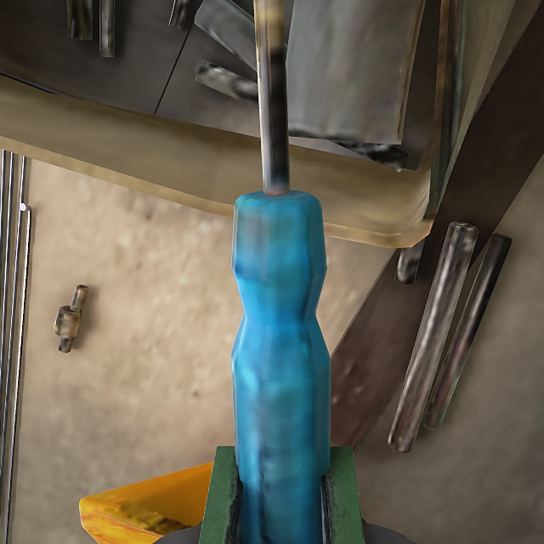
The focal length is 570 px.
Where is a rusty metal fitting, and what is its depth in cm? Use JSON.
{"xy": [65, 320], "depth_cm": 29.9}
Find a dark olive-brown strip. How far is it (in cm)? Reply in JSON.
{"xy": [80, 8], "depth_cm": 23.0}
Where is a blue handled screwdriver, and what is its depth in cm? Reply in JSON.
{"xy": [281, 293], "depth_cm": 12.1}
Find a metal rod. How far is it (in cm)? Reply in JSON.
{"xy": [436, 325], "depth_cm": 28.2}
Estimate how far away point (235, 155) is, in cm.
25.7
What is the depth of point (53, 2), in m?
0.241
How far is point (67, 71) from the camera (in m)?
0.249
